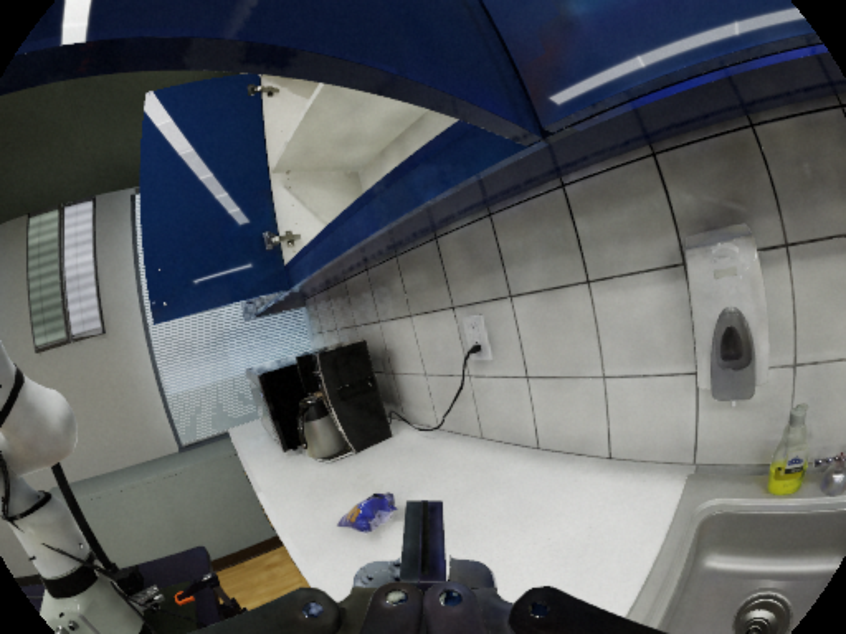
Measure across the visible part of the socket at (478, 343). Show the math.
Actual size ≈ 12.1 cm
Edge pixels: (472, 315), (482, 359)
Apparent size = √((482 - 472)² + (359 - 315)²) = 45 px
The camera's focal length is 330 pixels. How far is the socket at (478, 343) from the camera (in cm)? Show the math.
Distance from the camera = focal length · actual size / apparent size = 330 · 12.1 / 45 = 88.7 cm
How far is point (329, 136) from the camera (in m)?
0.814
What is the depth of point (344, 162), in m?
1.012
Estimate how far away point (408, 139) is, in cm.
88.8
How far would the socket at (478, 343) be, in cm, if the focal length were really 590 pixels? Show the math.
Distance from the camera = focal length · actual size / apparent size = 590 · 12.1 / 45 = 158.6 cm
